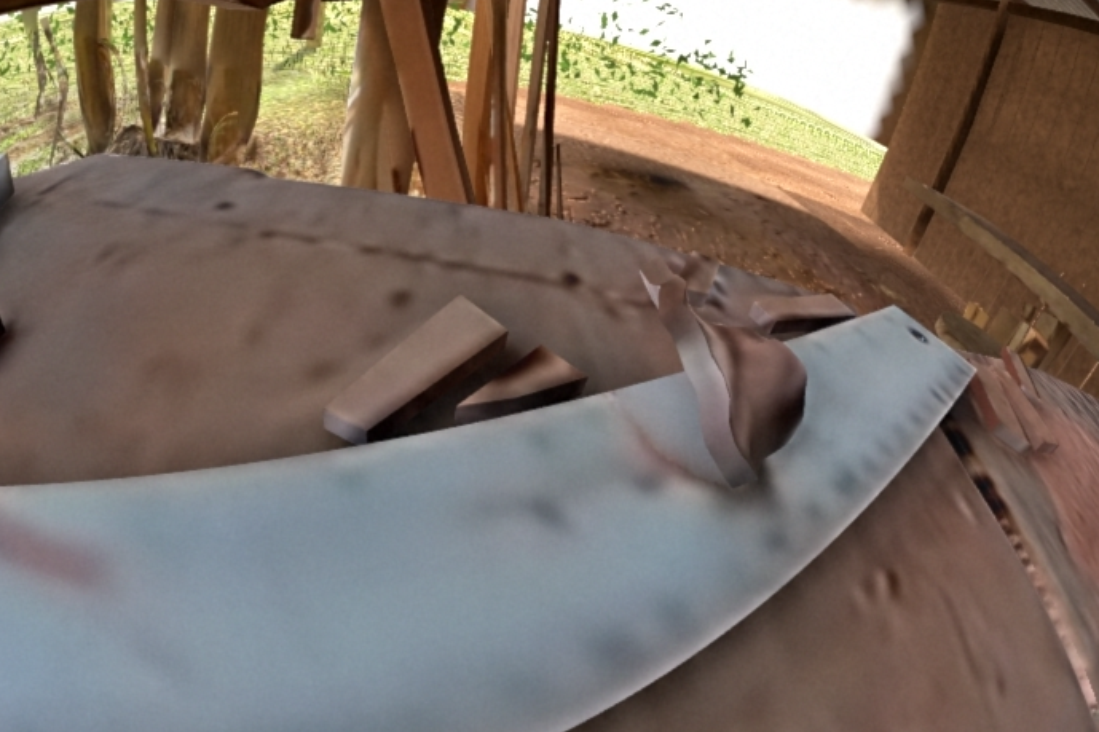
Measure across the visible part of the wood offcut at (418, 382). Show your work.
Real size ≈ 1.1 cm
Endpoints: (392, 349), (434, 401)
Size in pixels = √((434 - 392)² + (401 - 349)²) = 67 px
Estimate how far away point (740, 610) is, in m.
0.048
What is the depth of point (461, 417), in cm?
7.2
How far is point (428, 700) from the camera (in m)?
0.034
